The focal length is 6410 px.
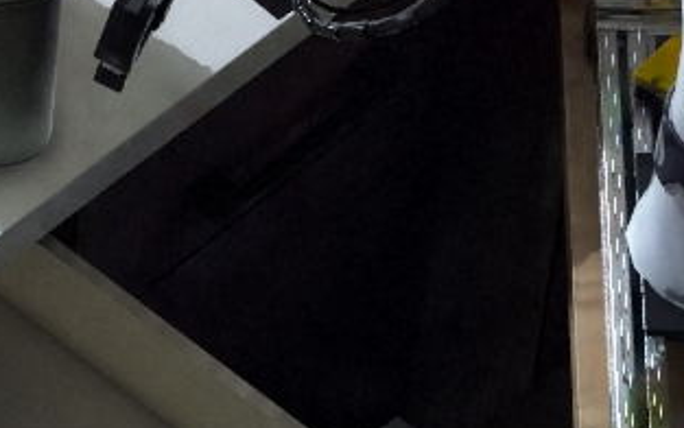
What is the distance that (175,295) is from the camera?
4758 mm

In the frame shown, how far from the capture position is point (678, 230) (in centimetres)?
457.5

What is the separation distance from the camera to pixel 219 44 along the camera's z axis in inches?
181.61

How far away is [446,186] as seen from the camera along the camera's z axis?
5035 millimetres

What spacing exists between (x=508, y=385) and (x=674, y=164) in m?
0.85

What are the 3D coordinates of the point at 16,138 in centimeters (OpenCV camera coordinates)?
(-22.8, -5.3, 449.7)

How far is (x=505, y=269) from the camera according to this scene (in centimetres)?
522.1

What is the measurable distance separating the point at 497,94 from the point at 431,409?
0.36 m

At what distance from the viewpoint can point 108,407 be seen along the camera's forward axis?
4595mm

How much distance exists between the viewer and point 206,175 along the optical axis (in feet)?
15.38

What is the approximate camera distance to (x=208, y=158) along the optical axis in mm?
4674

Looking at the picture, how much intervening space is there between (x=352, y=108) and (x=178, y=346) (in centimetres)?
30.2

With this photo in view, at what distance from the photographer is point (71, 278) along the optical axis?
4575mm

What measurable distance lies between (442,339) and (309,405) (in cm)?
18.2

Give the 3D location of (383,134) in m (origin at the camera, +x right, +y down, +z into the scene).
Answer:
(0.032, -0.061, 4.881)

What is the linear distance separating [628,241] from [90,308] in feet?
1.30

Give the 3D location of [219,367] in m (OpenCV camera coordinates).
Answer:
(-0.086, 0.109, 4.517)
